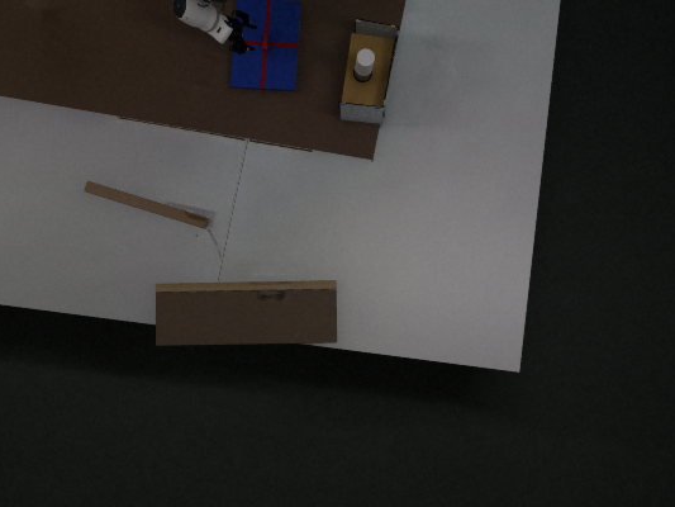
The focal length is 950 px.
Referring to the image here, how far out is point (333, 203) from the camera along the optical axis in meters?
3.423

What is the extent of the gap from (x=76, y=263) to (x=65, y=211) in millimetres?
194

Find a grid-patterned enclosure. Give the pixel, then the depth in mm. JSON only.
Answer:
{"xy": [372, 98], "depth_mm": 3315}

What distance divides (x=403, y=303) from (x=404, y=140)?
0.589 metres

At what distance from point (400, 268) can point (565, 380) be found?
3.573 feet

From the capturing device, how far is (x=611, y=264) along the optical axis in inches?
160.42

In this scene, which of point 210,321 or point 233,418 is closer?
point 210,321

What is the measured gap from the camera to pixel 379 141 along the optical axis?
11.291 ft

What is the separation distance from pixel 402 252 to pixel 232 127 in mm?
764

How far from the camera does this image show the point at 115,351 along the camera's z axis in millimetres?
4095

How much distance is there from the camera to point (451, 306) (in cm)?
337.4

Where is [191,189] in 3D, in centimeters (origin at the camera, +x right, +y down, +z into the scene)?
(-52.5, -23.1, 344.2)

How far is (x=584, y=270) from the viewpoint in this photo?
407.5 centimetres

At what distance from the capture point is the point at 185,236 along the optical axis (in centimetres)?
342.5

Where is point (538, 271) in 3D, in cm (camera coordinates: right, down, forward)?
(86.1, 7.8, 408.0)

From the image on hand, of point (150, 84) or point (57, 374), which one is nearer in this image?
point (150, 84)

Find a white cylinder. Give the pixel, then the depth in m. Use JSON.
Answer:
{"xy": [365, 56], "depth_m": 3.144}

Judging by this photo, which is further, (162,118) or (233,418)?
(233,418)

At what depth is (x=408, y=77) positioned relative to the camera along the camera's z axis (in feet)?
11.360
